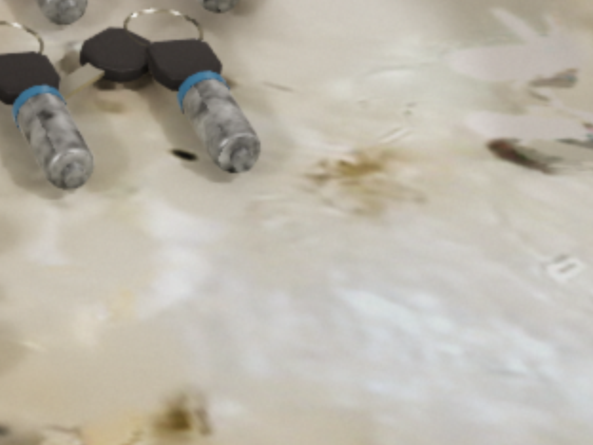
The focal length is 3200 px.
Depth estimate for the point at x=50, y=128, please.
0.855 meters

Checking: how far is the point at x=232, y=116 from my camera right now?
0.870 meters

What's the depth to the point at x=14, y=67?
0.884 meters

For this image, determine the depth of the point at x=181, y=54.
0.902 meters

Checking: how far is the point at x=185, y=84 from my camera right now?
0.886 meters

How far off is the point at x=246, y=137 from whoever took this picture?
0.865 meters

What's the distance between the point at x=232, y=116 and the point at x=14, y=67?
0.064 meters

